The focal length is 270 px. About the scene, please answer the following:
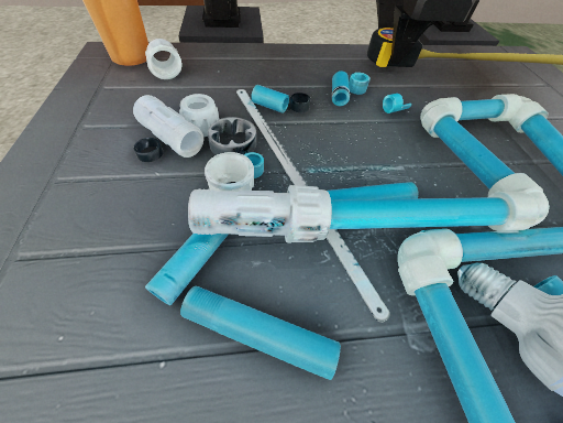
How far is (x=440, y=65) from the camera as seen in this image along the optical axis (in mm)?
429

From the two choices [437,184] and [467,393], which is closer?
[467,393]

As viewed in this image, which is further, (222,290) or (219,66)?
(219,66)

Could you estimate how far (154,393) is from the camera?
0.160 metres

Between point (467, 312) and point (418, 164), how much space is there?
0.155 m

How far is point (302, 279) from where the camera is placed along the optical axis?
20.7 cm

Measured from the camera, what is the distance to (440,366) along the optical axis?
0.177m

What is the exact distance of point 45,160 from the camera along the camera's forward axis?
0.868 ft

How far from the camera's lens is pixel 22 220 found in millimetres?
224

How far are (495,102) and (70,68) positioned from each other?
53.7 cm

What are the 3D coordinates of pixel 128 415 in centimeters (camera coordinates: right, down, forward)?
(-8.7, 11.6, 15.3)

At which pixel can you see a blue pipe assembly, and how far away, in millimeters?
(463, 362), 153 millimeters

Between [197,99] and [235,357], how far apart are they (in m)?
0.254

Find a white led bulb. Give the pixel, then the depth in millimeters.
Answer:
(543,355), 152 millimeters

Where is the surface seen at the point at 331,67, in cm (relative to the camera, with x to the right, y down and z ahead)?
(7.5, -21.5, 40.5)

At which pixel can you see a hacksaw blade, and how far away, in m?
(348, 260), 0.216 m

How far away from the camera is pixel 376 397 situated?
165mm

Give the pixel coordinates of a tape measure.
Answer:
(383,34)

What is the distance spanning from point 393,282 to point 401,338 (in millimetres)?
40

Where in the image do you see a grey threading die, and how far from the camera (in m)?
(216, 128), 0.289 m

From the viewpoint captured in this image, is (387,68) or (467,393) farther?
(387,68)

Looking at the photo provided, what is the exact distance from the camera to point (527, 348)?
0.161m
